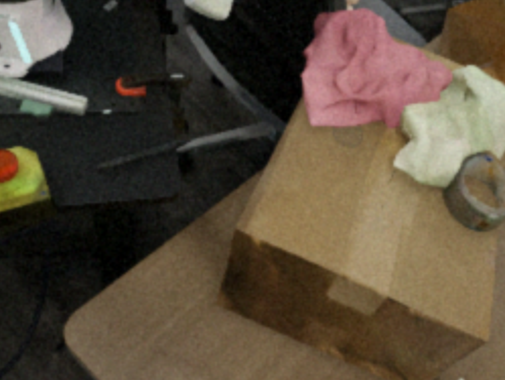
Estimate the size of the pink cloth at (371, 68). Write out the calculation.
True span ~ 21.8 cm
Edge pixels: (304, 68), (445, 68)
Span in pixels = 445 - 304 = 141 px
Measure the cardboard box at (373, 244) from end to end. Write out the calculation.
True span ~ 34.4 cm
Edge pixels: (253, 191), (492, 298)
Span in pixels = sqrt((492 - 253)**2 + (298 - 191)**2) = 262 px
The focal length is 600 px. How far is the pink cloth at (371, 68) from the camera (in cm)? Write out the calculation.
Depth = focal length * true span / span in pixels = 600 * 21.8 / 141 = 92.8 cm
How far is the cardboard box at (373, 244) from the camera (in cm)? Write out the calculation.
Depth = focal length * true span / span in pixels = 600 * 34.4 / 262 = 78.8 cm
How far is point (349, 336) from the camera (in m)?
0.877
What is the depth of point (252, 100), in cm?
144.2
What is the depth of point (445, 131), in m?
0.858
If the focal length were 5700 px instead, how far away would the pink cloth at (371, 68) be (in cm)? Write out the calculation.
Depth = focal length * true span / span in pixels = 5700 * 21.8 / 141 = 881.3 cm
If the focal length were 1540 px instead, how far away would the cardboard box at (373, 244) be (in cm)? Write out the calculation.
Depth = focal length * true span / span in pixels = 1540 * 34.4 / 262 = 202.2 cm
